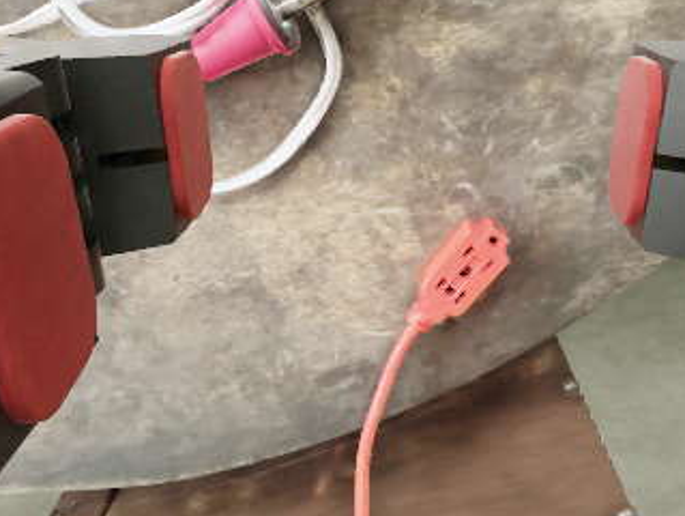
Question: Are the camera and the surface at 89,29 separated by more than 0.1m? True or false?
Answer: true

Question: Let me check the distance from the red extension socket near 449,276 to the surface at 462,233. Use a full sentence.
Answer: The 3D distance between the red extension socket near 449,276 and the surface at 462,233 comes to 0.023m.

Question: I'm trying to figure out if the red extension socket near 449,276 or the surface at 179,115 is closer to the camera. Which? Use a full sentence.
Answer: Measured from the camera, the closer of the red extension socket near 449,276 and the surface at 179,115 is the surface at 179,115.

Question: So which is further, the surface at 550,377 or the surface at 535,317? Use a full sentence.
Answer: Checking the surface at 550,377 against the surface at 535,317, the farther from the camera turns out to be the surface at 550,377.

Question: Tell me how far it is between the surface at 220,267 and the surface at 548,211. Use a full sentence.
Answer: The actual distance between the surface at 220,267 and the surface at 548,211 is close to 0.174m.

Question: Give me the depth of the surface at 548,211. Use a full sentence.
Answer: From the lens, the surface at 548,211 is about 0.328m away.

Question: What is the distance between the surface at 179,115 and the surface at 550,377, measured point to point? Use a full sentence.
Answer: As the crow flies, the surface at 179,115 to the surface at 550,377 is 0.372m.

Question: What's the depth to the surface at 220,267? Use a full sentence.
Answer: The z-distance from the camera to the surface at 220,267 is 0.353m.

